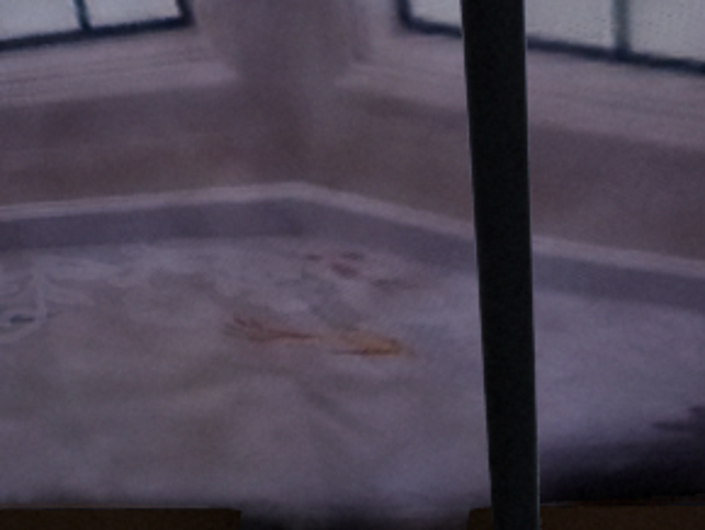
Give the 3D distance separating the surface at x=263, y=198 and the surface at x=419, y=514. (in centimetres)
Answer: The direct distance between the surface at x=263, y=198 and the surface at x=419, y=514 works out to 23.2 cm.
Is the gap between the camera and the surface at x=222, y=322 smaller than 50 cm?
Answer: no
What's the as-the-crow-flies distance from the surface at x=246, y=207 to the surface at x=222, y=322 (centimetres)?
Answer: Measured point to point, the surface at x=246, y=207 and the surface at x=222, y=322 are 7.7 cm apart.
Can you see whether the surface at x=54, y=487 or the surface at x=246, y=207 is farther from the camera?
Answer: In terms of distance to the camera, between the surface at x=54, y=487 and the surface at x=246, y=207 the larger belongs to the surface at x=54, y=487.
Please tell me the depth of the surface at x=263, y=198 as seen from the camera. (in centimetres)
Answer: The camera sees the surface at x=263, y=198 at a depth of 59.3 cm.
